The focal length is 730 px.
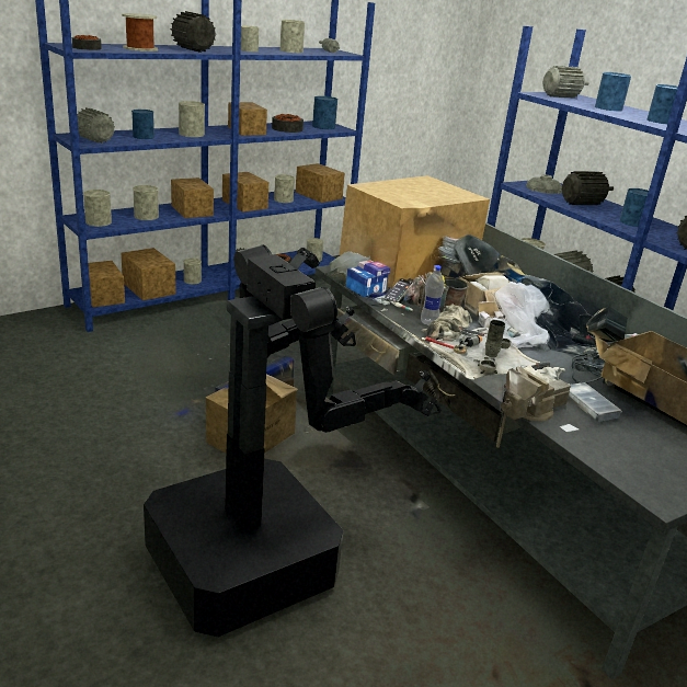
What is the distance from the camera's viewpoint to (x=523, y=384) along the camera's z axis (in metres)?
2.56

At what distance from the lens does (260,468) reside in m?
2.64

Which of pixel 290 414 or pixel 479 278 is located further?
pixel 290 414

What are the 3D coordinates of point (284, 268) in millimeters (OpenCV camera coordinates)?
(-194, -244, 2406)

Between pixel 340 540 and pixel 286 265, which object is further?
pixel 340 540

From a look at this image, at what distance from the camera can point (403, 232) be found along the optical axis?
3434 millimetres

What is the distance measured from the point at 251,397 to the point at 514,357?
3.867 feet

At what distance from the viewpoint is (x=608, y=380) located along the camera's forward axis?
2.86 m

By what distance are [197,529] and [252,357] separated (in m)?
0.75

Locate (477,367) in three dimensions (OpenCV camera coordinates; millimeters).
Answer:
(536, 97, 2943)

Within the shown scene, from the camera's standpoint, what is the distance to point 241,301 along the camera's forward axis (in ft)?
7.96

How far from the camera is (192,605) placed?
2520 millimetres

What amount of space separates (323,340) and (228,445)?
64.9cm

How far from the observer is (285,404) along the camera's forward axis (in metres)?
3.60

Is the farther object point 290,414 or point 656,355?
point 290,414

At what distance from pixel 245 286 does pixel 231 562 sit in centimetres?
97.4

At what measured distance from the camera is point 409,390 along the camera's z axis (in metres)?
2.56

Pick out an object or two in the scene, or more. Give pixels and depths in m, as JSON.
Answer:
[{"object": "big carton", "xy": [393, 226], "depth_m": 3.438}, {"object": "clear storage tray", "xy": [605, 409], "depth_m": 2.678}, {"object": "grey rag", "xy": [450, 320], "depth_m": 3.199}, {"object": "black cap", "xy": [477, 255], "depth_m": 3.440}, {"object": "white plastic bag", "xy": [533, 299], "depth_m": 3.228}, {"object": "cardboard box", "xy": [645, 361], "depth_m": 2.716}]
